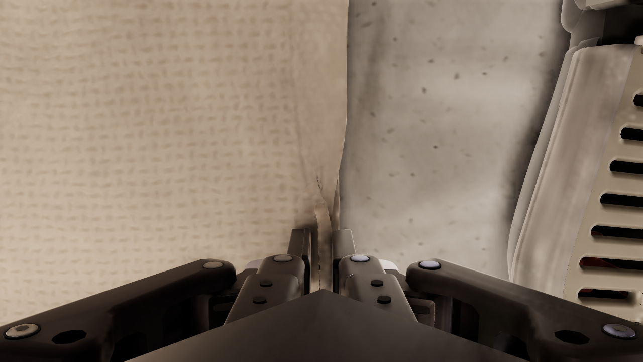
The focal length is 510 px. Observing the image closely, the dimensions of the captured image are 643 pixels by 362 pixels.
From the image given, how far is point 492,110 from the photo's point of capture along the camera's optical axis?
0.672 ft

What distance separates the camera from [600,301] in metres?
0.175

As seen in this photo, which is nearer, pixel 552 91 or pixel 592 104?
pixel 592 104

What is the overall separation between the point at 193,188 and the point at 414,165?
86mm

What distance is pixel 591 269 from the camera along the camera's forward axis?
0.172 m

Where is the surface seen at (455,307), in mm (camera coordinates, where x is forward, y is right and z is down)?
(137, 36, 34)

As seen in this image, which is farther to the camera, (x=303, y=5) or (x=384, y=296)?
(x=303, y=5)

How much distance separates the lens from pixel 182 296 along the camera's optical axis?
0.123 meters

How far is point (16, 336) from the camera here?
0.094 metres

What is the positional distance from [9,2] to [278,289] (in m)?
0.133

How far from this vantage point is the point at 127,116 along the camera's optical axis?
0.173m

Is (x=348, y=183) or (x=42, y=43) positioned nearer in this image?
(x=42, y=43)

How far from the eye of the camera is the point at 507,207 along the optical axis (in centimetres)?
21.3

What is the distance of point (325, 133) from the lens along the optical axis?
0.182 metres

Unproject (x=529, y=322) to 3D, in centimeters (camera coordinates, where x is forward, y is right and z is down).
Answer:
(10.6, 4.3, 2.9)

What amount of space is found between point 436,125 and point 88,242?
5.32 inches
